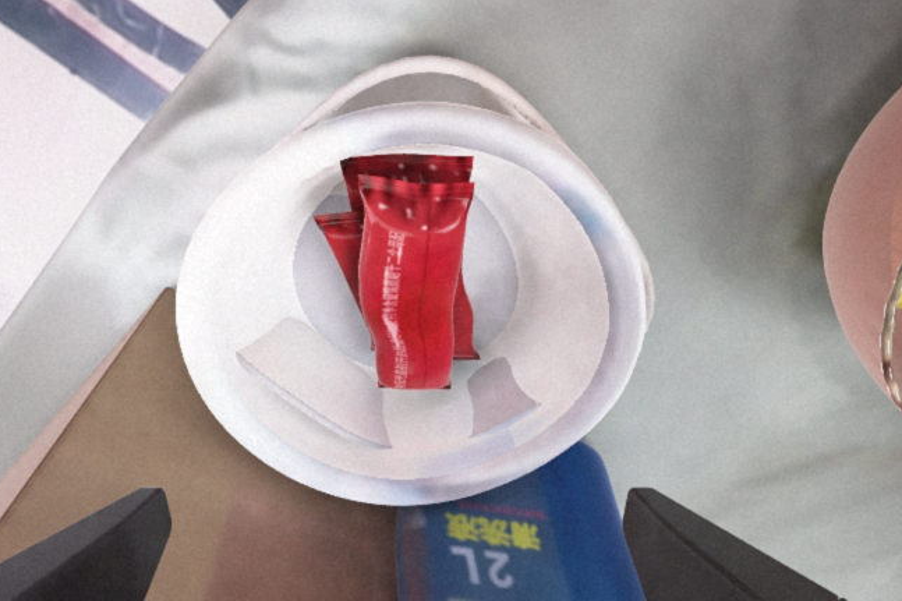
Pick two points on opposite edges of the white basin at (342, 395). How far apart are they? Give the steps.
True size ≈ 8.0 cm
Edge pixels: (260, 336), (384, 425)
Apparent size = √((384 - 260)² + (425 - 336)²) = 153 px
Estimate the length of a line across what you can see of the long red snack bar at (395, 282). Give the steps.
True size ≈ 3.9 cm
Edge pixels: (359, 280), (457, 286)
Apparent size = √((457 - 359)² + (286 - 280)²) = 98 px
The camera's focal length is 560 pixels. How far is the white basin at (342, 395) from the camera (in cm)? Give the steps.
Depth = focal length · true size / apparent size = 560 · 8.0 / 153 = 29.3 cm
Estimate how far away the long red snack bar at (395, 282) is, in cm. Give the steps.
Depth = focal length · true size / apparent size = 560 · 3.9 / 98 = 22.3 cm
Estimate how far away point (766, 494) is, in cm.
40.0
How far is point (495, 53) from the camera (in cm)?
23.9
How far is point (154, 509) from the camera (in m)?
0.100
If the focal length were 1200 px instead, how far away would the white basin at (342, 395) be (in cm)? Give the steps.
Depth = focal length · true size / apparent size = 1200 · 8.0 / 153 = 62.7 cm
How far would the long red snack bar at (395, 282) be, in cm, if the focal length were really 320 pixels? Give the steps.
Depth = focal length · true size / apparent size = 320 · 3.9 / 98 = 12.7 cm
